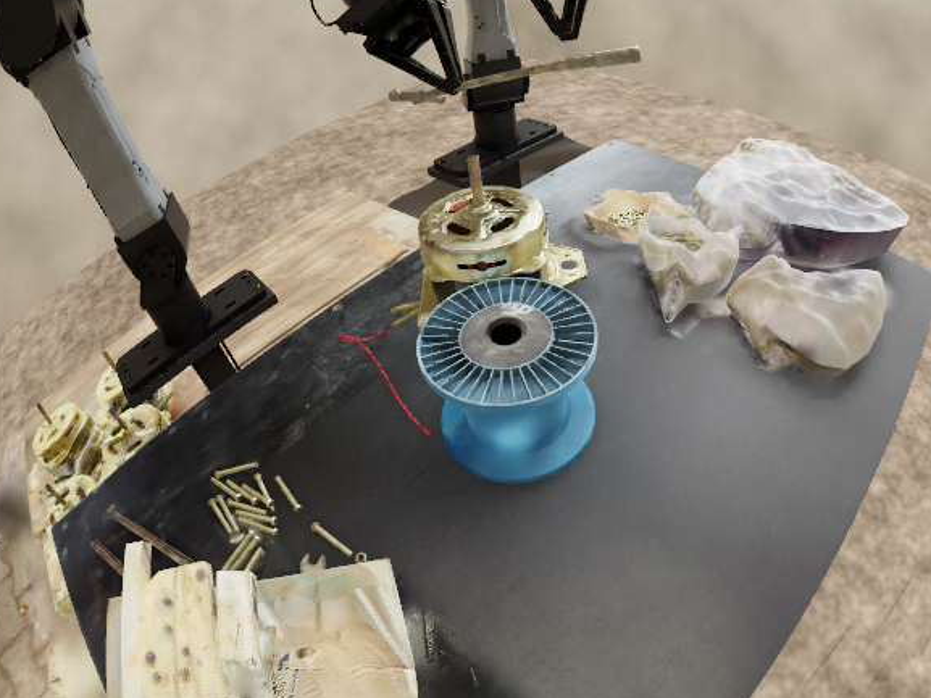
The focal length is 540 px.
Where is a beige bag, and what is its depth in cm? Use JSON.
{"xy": [791, 302], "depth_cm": 44.6}
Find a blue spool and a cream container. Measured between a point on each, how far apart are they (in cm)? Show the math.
Blue spool: pixel (497, 340), depth ≈ 38.1 cm
Cream container: pixel (326, 660), depth ≈ 26.7 cm
Gap in the image plane ≈ 21.3 cm
Depth gap = 38.1 - 26.7 = 11.4 cm
Total distance = √(gap in the image plane² + depth gap²) = √(21.3² + 11.4²) = 24.2 cm
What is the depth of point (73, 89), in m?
0.284
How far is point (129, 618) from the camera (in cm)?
21.6
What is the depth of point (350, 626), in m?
0.292
